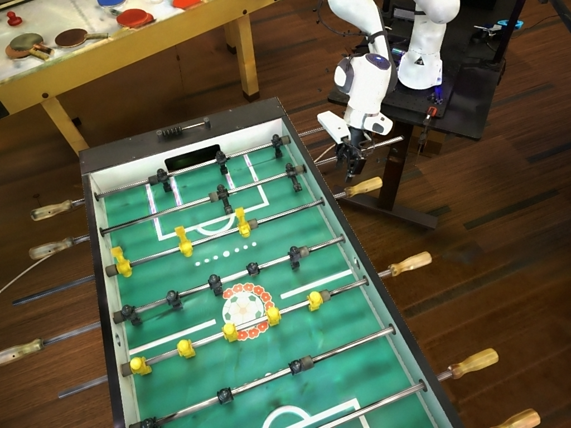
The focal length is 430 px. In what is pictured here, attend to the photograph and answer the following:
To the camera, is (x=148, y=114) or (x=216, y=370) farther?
(x=148, y=114)

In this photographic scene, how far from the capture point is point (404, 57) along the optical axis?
5.335 ft

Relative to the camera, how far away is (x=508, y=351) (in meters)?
1.87

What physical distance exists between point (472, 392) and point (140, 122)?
2426 millimetres

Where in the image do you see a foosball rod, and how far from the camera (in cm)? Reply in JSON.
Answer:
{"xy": [125, 311], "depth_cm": 113.0}

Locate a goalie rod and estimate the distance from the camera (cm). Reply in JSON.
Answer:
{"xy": [161, 175], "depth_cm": 141.6}

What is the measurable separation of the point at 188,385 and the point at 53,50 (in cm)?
170.3

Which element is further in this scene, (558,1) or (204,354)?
(558,1)

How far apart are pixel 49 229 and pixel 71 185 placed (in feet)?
1.03

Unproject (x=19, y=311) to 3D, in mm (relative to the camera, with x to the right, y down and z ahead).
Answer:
(-1288, 474, 2072)

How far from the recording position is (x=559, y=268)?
2.08 metres

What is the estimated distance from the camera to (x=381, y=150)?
8.469 feet

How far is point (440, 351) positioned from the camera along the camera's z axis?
187.9 centimetres

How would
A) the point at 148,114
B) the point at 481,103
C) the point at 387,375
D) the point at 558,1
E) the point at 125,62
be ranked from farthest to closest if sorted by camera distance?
the point at 148,114, the point at 125,62, the point at 481,103, the point at 558,1, the point at 387,375

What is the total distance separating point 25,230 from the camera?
2350 millimetres

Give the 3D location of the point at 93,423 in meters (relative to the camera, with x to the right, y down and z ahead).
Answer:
(-0.793, 0.867, 1.770)

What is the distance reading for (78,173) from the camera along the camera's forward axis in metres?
2.58

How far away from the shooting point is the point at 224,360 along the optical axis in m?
1.15

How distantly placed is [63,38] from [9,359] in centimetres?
157.3
